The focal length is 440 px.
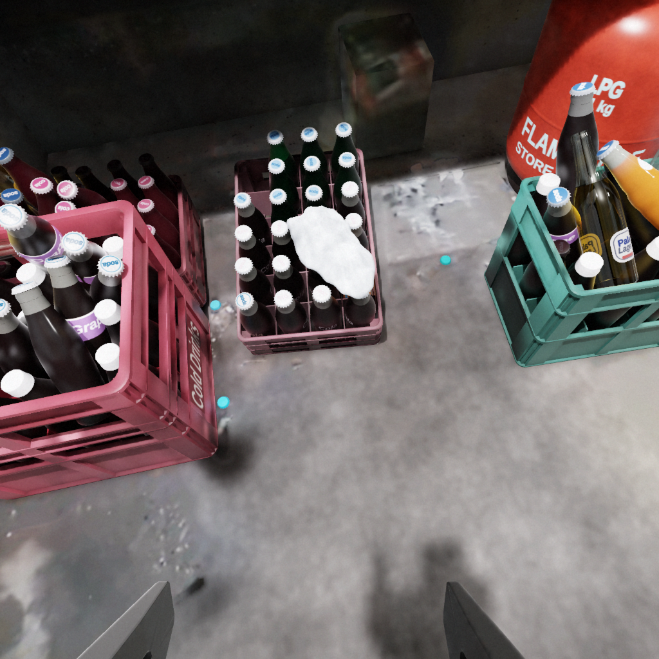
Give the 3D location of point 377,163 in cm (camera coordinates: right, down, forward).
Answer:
(12.0, -41.7, 111.1)

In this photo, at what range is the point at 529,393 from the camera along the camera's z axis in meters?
0.81

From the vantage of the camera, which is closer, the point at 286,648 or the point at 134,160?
the point at 286,648

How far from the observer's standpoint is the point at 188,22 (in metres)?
1.00

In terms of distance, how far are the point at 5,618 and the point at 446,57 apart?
152.8cm

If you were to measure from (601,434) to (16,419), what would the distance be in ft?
2.88

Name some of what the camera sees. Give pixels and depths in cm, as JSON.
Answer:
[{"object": "small bottle", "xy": [44, 333], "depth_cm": 54.1}, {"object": "tall red crate", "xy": [179, 436], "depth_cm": 66.7}, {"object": "green crate", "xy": [562, 310], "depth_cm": 65.5}, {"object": "box", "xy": [401, 70], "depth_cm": 92.8}]

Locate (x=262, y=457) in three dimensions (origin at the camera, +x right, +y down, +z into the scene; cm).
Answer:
(-11.9, 22.9, 79.3)

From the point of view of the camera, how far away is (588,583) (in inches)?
26.35

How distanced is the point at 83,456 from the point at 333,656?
18.61 inches

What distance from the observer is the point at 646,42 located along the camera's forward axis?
0.66 m

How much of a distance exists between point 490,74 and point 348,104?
0.47 m

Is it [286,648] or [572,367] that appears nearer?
[286,648]

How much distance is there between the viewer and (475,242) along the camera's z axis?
97.6 centimetres

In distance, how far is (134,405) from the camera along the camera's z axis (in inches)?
21.09

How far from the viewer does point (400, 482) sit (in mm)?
755

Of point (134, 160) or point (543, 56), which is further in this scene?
point (134, 160)

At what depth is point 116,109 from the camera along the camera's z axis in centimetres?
114.6
